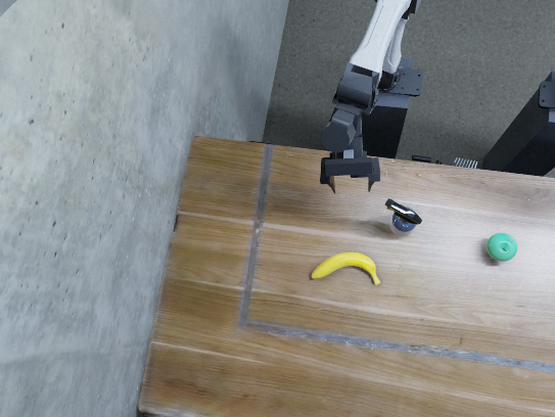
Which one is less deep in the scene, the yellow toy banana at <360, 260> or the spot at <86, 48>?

spot at <86, 48>

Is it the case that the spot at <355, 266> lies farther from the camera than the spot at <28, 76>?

Yes.

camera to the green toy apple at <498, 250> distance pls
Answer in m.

1.44

